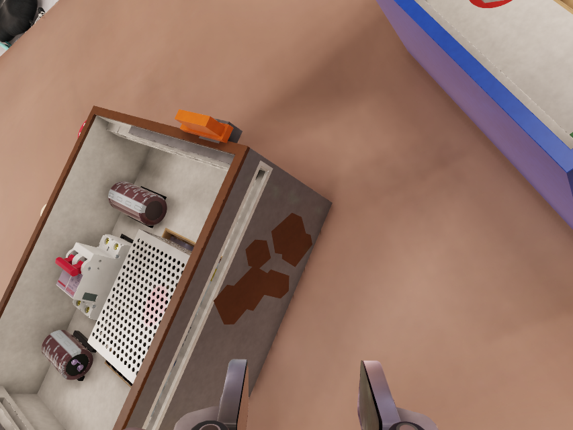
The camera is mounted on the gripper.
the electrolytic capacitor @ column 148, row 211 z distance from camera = 45.0 cm
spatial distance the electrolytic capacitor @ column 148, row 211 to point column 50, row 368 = 20.2 cm
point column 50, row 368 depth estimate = 49.5 cm
